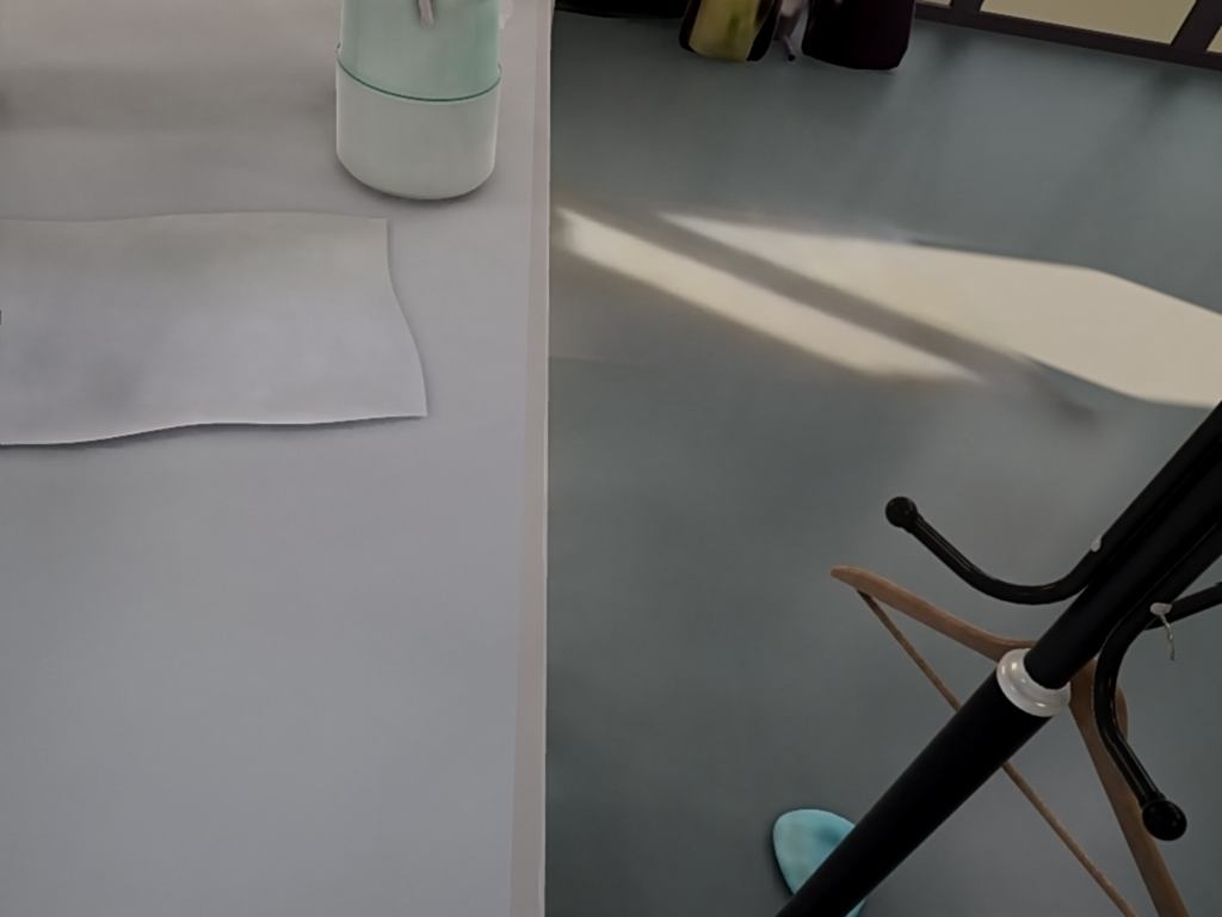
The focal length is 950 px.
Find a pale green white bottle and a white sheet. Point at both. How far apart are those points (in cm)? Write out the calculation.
Pale green white bottle: at (399, 102), depth ≈ 54.7 cm
White sheet: at (285, 315), depth ≈ 49.5 cm
Gap across the image ≈ 13.9 cm
Depth gap = 54.7 - 49.5 = 5.2 cm
Straight-line distance = √(gap across the image² + depth gap²) = √(13.9² + 5.2²) = 14.8 cm
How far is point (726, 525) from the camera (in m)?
2.062
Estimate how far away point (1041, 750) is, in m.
1.810
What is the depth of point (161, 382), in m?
0.446
